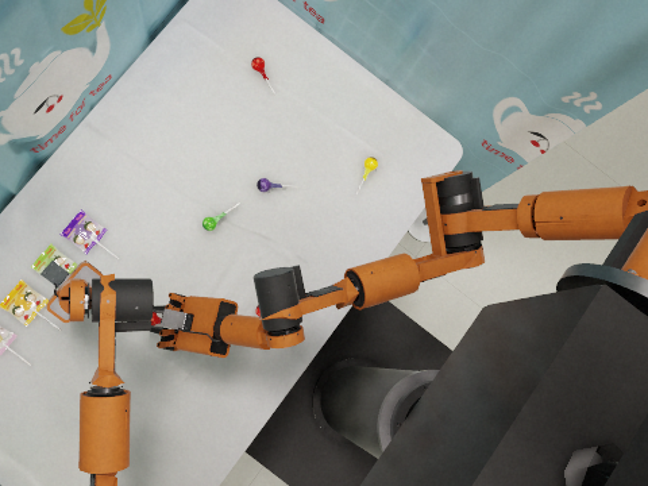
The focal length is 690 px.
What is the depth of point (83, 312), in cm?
82.2
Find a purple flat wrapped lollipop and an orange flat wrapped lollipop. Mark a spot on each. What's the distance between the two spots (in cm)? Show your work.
Purple flat wrapped lollipop: at (76, 230), depth ≈ 121.7 cm
Orange flat wrapped lollipop: at (24, 303), depth ≈ 118.7 cm
Difference in the image plane ≈ 14.8 cm
Depth difference = 121.7 - 118.7 = 3.0 cm
Distance = √(difference in the image plane² + depth difference²) = √(14.8² + 3.0²) = 15.1 cm
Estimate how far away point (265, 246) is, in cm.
126.6
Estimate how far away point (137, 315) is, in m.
0.844
